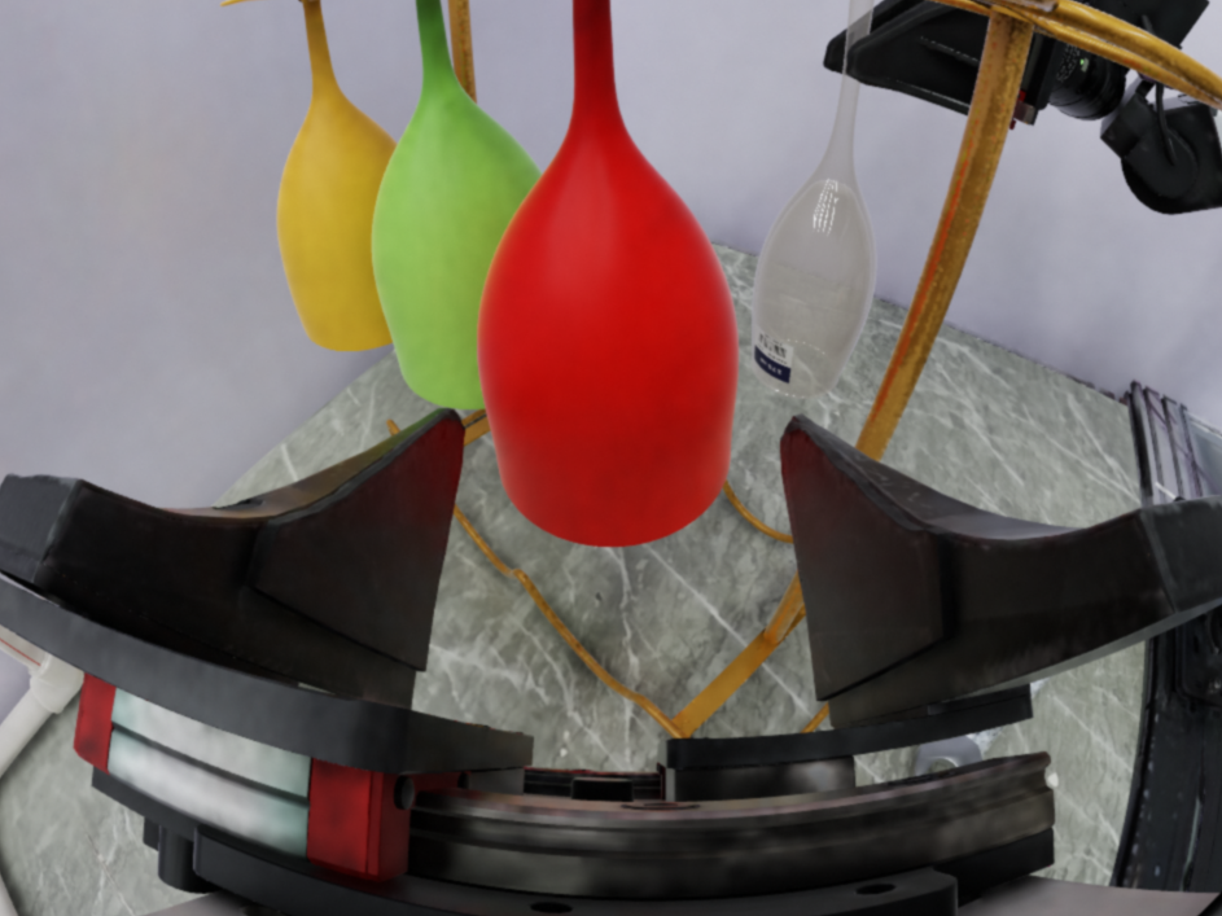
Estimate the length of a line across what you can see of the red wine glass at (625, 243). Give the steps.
True span ≈ 5.3 cm
Opposite edges: (498, 243), (711, 243)
Span in pixels = 711 - 498 = 213 px
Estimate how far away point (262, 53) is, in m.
0.282
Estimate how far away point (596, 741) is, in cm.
27.9
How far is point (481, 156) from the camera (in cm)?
16.9
